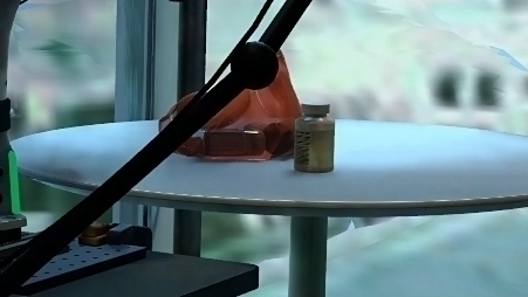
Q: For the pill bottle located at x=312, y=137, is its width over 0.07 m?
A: no
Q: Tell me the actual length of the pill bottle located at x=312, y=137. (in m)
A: roughly 0.08 m
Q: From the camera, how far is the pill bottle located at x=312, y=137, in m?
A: roughly 2.61 m
